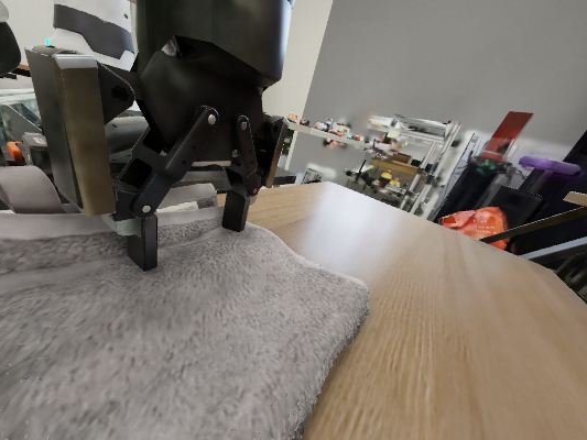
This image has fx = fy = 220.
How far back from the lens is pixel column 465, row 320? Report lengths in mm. 200 mm
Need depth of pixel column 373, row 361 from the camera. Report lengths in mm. 133 mm
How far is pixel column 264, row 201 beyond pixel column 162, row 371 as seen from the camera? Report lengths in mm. 242 mm
